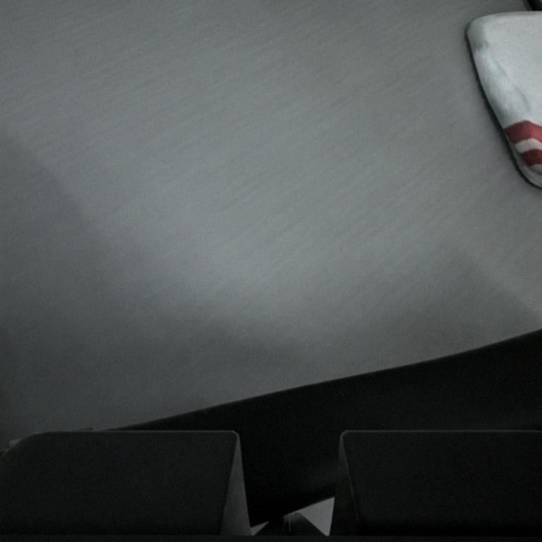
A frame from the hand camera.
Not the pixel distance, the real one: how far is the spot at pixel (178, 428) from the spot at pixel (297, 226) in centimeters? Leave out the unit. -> 14.0
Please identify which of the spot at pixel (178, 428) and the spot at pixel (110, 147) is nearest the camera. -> spot at pixel (178, 428)
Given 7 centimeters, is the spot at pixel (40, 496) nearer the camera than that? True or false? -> true
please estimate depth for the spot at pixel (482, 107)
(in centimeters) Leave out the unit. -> 33.1
